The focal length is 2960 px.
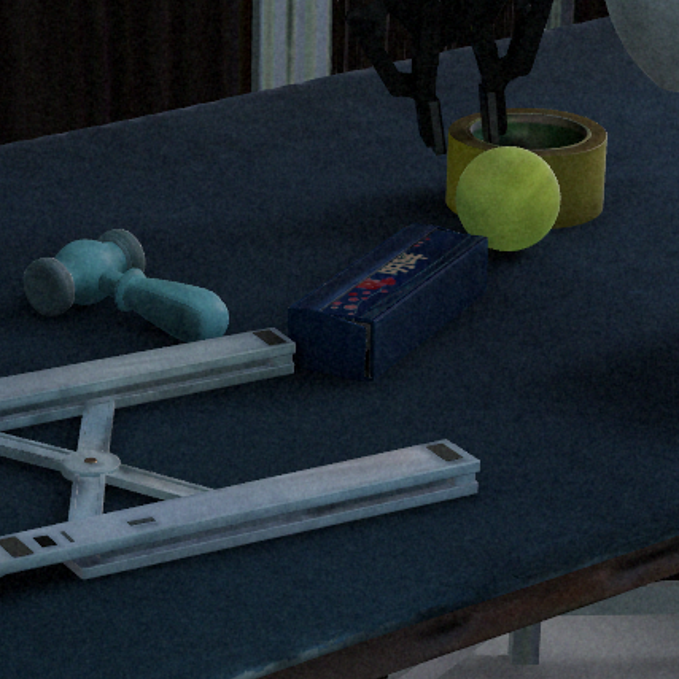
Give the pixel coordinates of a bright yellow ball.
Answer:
(496,205)

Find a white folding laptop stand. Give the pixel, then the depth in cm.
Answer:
(69,395), 158.0 cm

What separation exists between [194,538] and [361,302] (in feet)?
0.868

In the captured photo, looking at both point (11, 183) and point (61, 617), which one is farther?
point (11, 183)

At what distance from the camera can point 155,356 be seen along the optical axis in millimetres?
1620

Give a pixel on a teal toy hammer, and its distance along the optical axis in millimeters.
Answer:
(108, 263), 1735 millimeters

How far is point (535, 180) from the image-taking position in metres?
1.816

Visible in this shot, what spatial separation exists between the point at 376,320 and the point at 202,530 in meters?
0.244

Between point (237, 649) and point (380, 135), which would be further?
point (380, 135)

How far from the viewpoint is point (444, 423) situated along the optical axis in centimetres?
159.1

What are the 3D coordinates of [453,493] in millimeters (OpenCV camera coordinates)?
(58, 78, 1498)

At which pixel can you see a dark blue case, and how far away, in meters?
(447, 274), 1.715 meters

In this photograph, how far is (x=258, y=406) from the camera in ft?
5.278

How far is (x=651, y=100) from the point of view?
2157 mm

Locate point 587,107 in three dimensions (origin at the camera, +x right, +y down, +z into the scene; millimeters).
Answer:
(179, -167, 2139)

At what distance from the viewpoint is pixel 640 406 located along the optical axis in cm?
162.0

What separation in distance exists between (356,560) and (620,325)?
1.175 ft

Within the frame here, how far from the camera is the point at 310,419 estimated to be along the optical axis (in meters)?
1.594

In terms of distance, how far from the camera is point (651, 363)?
1.679 metres

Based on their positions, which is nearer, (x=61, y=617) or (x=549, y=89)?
(x=61, y=617)

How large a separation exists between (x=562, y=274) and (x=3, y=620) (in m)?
0.559
